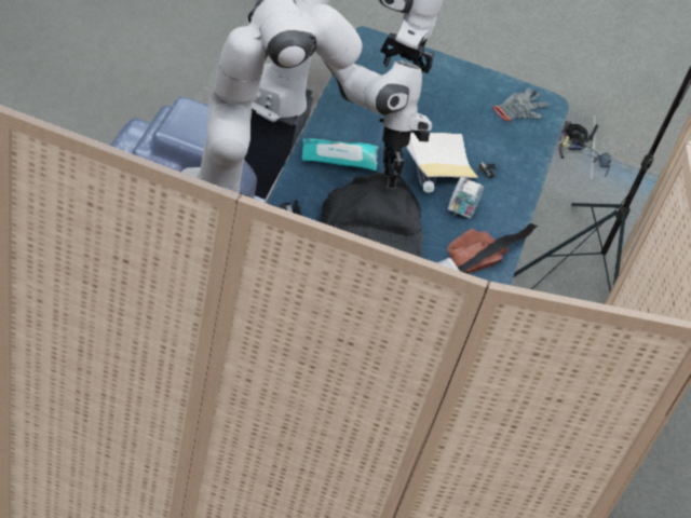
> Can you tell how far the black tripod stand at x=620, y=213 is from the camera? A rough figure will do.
16 ft
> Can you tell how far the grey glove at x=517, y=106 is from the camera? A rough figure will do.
14 ft
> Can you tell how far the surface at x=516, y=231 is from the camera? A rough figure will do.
13 ft
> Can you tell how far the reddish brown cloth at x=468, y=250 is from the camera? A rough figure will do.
13 ft
